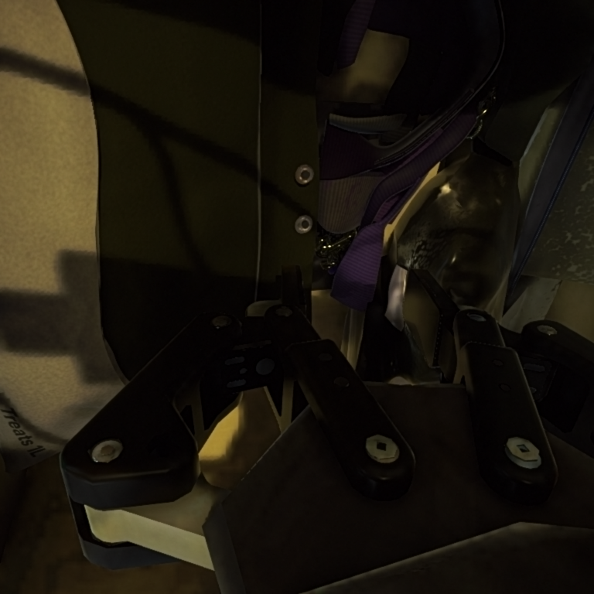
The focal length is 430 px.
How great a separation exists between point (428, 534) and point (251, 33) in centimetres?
14.5

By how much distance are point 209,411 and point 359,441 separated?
0.055 metres

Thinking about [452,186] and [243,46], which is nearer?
[243,46]

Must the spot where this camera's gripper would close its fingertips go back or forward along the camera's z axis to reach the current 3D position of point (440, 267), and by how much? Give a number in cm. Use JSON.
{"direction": "forward", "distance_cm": 3.4}

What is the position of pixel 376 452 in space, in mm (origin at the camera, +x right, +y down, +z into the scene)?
(13, 26, 73)

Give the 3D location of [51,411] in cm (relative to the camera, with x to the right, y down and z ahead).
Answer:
(-8.9, 4.1, 15.5)

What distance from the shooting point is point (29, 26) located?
107 millimetres

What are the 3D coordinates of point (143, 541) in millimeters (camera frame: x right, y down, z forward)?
(-28, 45, 78)

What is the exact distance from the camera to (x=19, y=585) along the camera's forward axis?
7.42 inches

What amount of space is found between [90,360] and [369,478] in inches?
4.40

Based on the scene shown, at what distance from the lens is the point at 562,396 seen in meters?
0.125

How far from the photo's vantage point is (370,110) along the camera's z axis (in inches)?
8.60

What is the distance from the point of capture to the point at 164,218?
0.477 ft

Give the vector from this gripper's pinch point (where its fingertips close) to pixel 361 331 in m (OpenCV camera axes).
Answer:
(0.015, 0.023, 0.071)

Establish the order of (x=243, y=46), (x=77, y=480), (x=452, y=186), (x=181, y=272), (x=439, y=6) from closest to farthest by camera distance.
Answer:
(x=77, y=480) → (x=243, y=46) → (x=181, y=272) → (x=439, y=6) → (x=452, y=186)

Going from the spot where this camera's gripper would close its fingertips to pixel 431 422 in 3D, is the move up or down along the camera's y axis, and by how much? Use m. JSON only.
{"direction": "down", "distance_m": 0.030}

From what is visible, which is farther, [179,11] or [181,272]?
[181,272]

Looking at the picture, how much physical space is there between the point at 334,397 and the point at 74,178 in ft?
0.311

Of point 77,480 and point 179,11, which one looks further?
point 179,11

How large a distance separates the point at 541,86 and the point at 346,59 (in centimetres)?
8.8

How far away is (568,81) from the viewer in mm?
186

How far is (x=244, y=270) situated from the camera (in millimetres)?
184

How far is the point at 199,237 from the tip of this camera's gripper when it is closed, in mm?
63

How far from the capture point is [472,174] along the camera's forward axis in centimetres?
22.3

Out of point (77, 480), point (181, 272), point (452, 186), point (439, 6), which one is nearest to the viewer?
point (77, 480)

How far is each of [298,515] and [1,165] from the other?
11.5 cm

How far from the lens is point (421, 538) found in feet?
0.217
